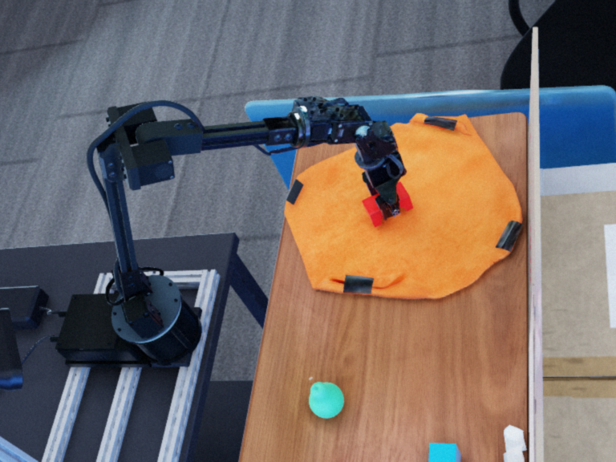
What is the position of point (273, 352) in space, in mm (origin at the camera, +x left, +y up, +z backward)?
(45, -156, -1131)

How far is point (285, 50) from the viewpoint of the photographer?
99.67 inches

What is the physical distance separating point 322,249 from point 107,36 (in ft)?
6.223

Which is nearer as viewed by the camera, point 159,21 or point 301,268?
point 301,268

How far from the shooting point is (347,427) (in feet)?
3.411

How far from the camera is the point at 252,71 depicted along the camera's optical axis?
2.523 m

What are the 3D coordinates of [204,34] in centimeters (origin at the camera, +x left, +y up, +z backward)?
(31.6, 60.3, -269.1)

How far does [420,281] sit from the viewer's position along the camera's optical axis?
1.118 m

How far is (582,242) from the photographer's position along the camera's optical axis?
1.053m

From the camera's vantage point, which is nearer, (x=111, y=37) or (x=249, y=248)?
(x=249, y=248)

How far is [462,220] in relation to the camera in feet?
3.779

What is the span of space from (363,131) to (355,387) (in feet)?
1.010

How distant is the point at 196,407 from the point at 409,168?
438 millimetres

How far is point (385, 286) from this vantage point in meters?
1.125

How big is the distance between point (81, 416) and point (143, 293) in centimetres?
23.3

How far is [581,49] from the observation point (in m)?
1.596

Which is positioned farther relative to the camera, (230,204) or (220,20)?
(220,20)

